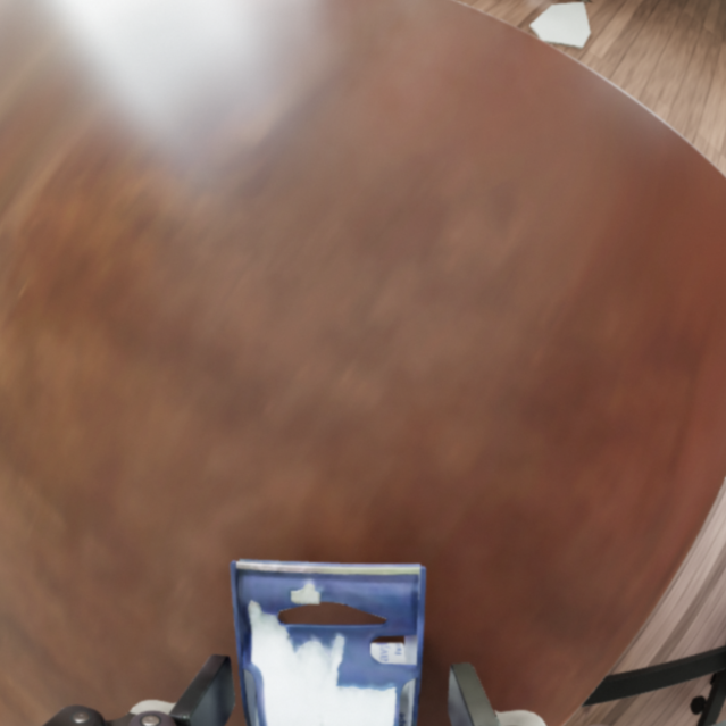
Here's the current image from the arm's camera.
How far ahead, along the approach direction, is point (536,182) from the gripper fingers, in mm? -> 29 mm.
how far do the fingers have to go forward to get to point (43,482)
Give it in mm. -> 29 mm.
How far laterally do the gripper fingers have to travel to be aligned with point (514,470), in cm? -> 6.5 cm right.
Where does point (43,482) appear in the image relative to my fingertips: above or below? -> Above.
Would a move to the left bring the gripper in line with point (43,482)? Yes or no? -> Yes.
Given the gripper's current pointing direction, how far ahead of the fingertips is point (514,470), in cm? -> 2.9 cm.
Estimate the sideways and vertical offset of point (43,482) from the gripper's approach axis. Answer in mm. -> 145 mm left and 58 mm up.
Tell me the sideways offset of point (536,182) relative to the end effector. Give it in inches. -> 3.3 in right.
